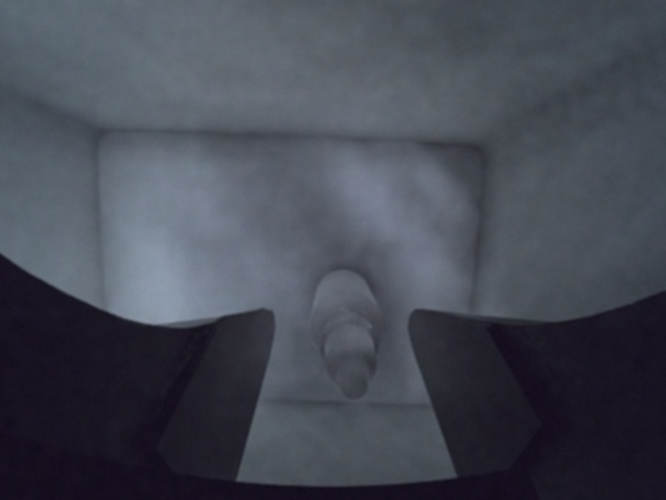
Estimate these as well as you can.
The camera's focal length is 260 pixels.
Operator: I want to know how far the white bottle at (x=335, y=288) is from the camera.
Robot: The depth is 113 mm.
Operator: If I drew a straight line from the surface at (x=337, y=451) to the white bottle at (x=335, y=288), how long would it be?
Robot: Just about 83 mm.
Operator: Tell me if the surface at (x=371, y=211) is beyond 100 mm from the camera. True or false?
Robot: true
